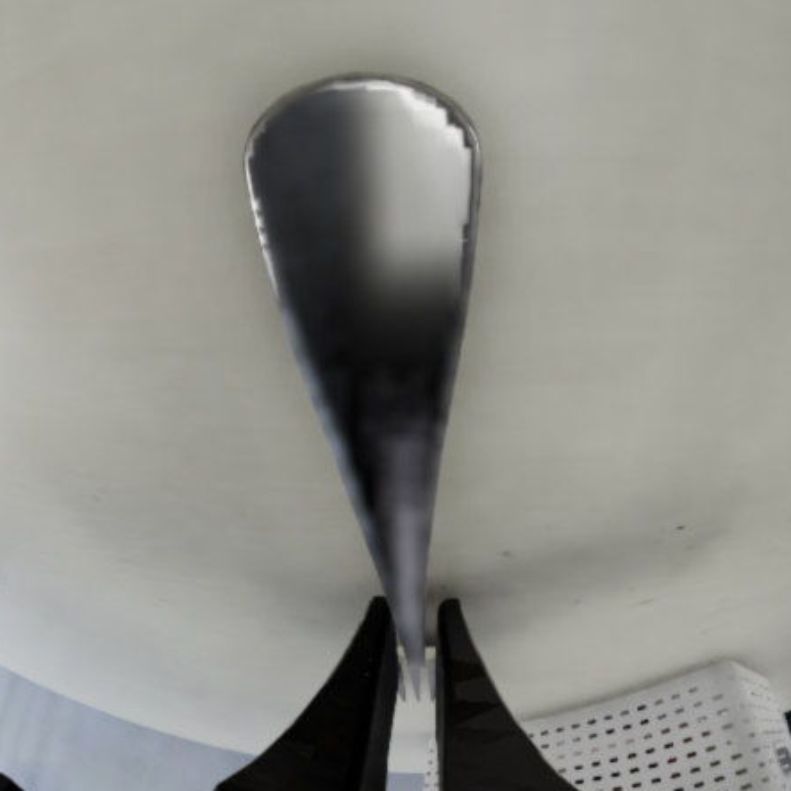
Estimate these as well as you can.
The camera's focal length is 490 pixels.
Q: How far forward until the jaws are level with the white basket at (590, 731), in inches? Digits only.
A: 1.3
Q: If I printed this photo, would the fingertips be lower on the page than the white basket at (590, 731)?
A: no
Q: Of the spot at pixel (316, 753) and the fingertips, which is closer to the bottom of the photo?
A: the spot at pixel (316, 753)
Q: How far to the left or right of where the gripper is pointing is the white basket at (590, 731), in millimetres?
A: right 80
